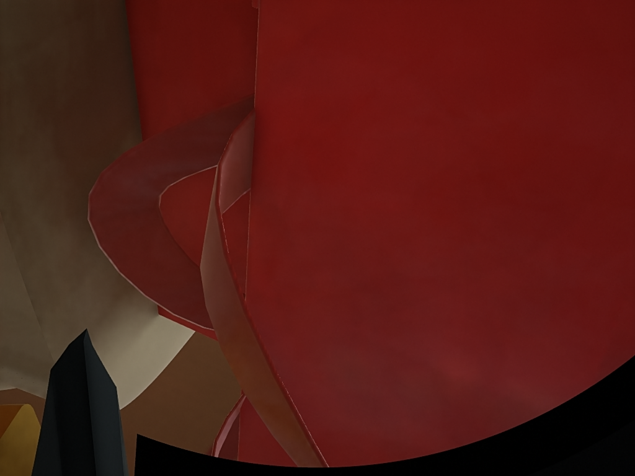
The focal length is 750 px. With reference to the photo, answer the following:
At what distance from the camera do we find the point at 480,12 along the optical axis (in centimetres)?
7.5

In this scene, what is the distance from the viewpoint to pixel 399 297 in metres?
0.104

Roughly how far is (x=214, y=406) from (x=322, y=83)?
1.594ft

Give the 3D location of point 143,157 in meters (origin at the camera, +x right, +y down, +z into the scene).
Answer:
(-0.031, -0.014, 0.132)

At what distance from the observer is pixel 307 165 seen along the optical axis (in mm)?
97

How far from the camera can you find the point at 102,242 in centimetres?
15.0

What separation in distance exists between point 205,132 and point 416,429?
0.060 m

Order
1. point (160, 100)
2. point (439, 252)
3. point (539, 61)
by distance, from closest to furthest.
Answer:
point (539, 61) < point (439, 252) < point (160, 100)

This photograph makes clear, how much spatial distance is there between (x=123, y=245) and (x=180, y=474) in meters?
0.139

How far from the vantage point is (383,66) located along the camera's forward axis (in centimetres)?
8.3

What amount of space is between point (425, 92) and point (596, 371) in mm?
43

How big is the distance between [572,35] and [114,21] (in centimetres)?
10.9

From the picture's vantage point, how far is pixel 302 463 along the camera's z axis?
0.270ft

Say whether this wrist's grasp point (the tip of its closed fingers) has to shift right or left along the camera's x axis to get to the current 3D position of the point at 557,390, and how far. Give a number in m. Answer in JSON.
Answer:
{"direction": "right", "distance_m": 0.027}

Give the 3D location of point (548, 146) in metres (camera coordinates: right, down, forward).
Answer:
(0.025, -0.010, 0.080)

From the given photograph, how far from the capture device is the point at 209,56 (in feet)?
0.510

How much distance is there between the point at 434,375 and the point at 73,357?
0.098 m

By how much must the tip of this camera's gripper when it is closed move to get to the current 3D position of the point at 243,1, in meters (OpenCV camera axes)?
(-0.020, -0.073, 0.029)

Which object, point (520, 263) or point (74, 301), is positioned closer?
point (520, 263)

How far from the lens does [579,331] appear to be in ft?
0.307

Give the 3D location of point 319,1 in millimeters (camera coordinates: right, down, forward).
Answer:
(0, -26, 82)

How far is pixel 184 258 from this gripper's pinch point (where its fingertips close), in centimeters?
5.7

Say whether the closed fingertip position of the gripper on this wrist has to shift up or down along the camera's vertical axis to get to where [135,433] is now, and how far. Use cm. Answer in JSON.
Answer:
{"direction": "down", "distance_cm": 10.7}

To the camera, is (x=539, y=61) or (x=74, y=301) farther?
(x=74, y=301)

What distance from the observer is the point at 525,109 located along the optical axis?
79mm

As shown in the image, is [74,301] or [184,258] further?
[74,301]

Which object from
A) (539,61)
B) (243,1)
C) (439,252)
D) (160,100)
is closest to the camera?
(539,61)
